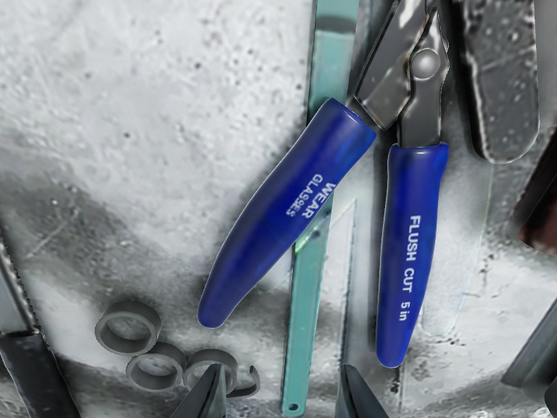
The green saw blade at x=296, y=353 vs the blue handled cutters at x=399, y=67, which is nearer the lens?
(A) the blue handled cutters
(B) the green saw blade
(A)

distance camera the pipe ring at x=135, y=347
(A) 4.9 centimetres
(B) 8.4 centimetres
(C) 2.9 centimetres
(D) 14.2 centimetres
(D)

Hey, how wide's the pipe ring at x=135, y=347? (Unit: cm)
2.2 centimetres.

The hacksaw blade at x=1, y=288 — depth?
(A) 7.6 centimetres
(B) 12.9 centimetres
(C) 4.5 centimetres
(B)

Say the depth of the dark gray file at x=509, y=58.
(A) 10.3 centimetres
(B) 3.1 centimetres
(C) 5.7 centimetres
(A)

